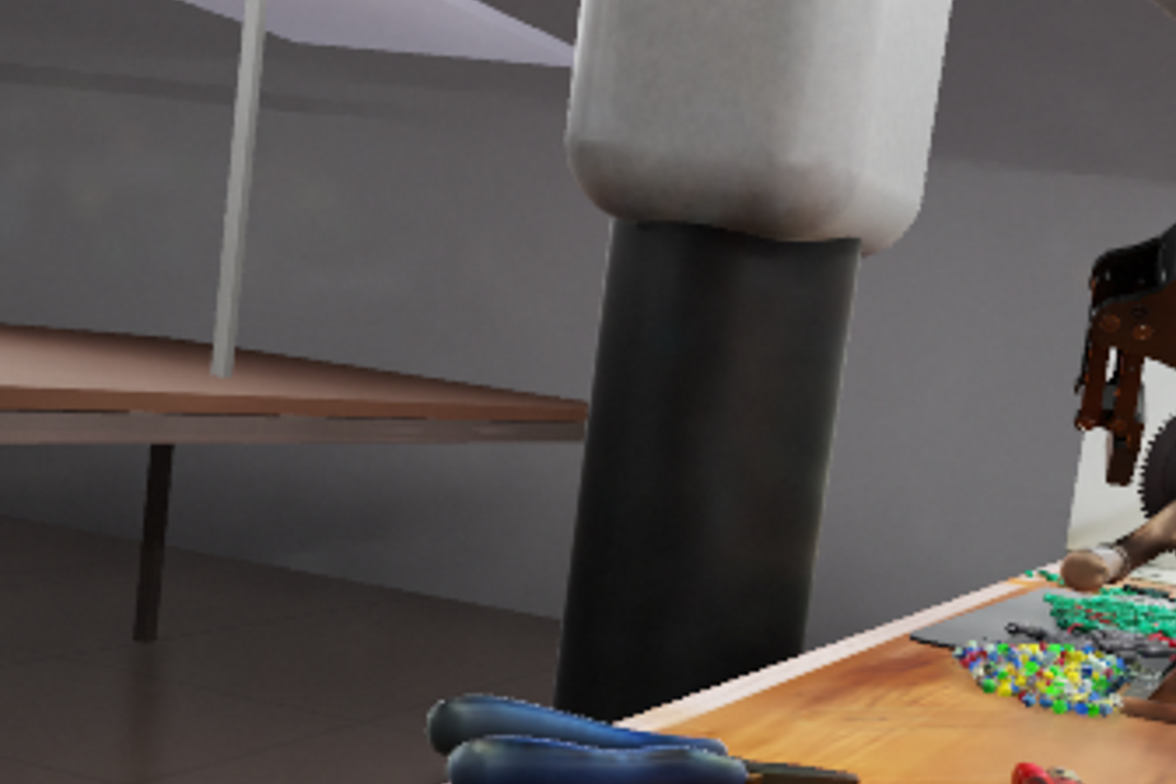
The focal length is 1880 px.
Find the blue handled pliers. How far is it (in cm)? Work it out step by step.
Location: (523, 750)
Opposite edges: (430, 742), (860, 779)
Size in the image = √((860 − 430)² + (779 − 742)²) = 432 px
Physical size ≈ 12.6 cm
Depth = focal length × physical size ÷ size in the image = 1880 × 12.6 ÷ 432 = 54.8 cm
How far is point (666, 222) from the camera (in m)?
0.913
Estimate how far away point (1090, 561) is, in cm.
70.6
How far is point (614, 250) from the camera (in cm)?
94.6
